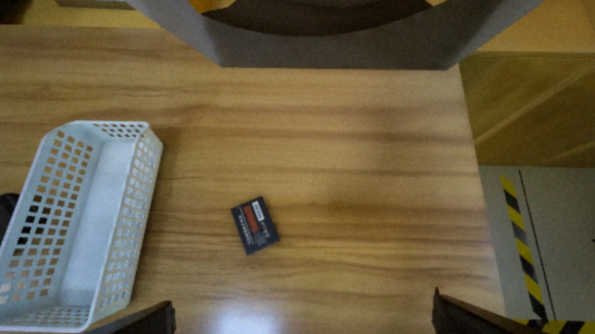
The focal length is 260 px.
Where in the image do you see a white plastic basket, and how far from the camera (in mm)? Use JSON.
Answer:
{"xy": [108, 208], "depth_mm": 394}

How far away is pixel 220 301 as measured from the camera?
1.147 feet

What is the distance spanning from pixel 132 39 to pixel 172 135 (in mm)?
233

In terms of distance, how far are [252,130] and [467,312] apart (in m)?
0.394

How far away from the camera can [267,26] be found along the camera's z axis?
0.020 metres

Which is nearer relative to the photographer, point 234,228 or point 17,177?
point 234,228

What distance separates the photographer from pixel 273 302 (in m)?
0.347

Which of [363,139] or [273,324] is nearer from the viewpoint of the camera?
[273,324]

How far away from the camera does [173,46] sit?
0.497 metres

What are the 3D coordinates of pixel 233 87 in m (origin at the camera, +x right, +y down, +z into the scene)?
(-0.113, -0.142, 0.462)

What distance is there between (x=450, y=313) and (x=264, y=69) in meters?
0.465

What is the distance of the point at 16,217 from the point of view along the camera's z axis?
1.026 ft

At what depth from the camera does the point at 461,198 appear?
1.262ft

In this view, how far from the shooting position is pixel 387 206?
384mm

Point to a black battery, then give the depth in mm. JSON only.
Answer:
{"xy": [244, 215], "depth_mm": 378}

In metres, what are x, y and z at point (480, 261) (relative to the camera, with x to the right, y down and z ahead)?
(0.259, 0.132, 0.355)

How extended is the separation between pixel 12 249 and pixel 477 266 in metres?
0.589

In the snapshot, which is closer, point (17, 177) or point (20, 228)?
point (20, 228)

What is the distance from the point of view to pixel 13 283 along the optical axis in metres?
0.309
